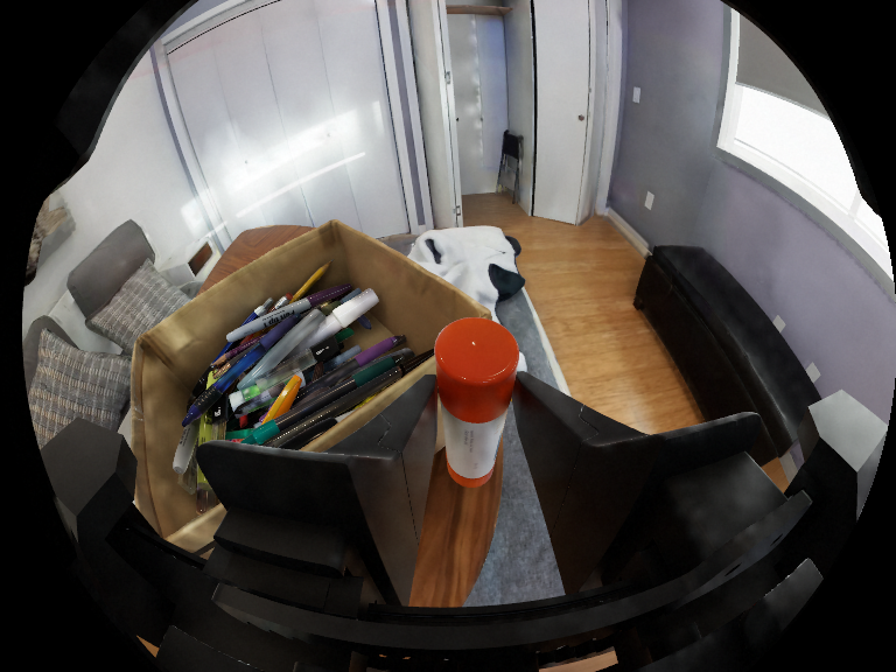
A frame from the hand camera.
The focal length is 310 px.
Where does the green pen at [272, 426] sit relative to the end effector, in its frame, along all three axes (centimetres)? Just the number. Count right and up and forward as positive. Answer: -11.9, -5.9, +4.2
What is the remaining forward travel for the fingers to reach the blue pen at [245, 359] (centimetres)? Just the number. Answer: 9.9
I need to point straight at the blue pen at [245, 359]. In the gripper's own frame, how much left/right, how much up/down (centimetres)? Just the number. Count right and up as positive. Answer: -17.3, -4.0
